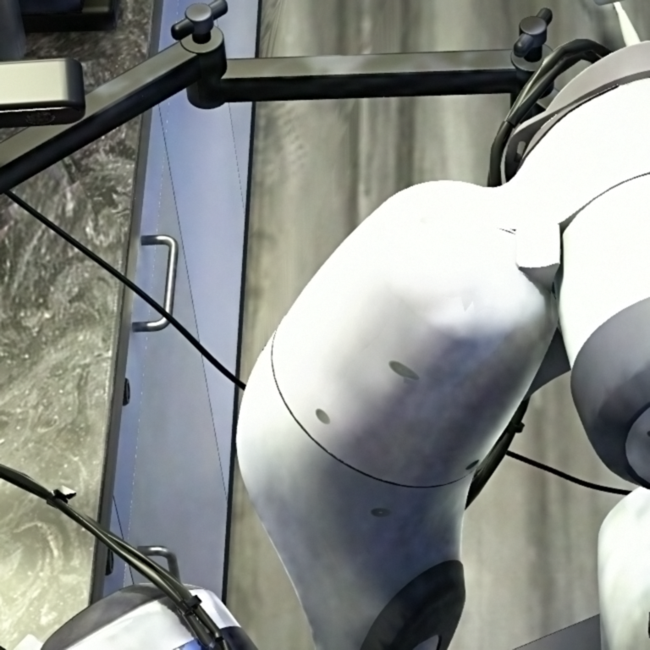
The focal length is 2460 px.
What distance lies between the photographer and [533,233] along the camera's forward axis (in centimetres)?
103.6

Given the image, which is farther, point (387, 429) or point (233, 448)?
point (233, 448)

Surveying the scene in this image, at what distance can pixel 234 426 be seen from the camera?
2868mm

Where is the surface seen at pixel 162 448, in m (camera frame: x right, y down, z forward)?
(-0.148, 0.113, 2.250)

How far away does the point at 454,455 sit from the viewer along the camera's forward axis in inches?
41.98

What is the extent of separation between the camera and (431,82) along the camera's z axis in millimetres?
1617

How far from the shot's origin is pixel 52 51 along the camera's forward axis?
213.3 cm

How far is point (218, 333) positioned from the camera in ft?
8.944

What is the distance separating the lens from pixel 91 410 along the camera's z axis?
1863 mm

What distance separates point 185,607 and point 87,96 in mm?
451

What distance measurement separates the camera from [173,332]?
2345 millimetres

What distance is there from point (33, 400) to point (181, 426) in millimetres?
521

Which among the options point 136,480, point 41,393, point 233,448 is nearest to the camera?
point 41,393

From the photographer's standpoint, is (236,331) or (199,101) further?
(236,331)

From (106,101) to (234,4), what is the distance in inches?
57.44

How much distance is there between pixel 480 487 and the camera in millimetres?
1198

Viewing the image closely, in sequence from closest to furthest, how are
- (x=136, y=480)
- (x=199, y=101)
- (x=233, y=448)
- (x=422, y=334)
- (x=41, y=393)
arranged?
(x=422, y=334) < (x=199, y=101) < (x=41, y=393) < (x=136, y=480) < (x=233, y=448)

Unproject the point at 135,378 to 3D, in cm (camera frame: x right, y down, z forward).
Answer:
(-16.1, 4.6, 209.7)

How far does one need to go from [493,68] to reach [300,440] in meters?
0.587

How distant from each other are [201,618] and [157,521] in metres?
0.960

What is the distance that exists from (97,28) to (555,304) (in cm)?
114.6

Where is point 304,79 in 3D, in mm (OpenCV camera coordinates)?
(-14, -161, 1620)

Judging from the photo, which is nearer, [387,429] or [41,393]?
[387,429]
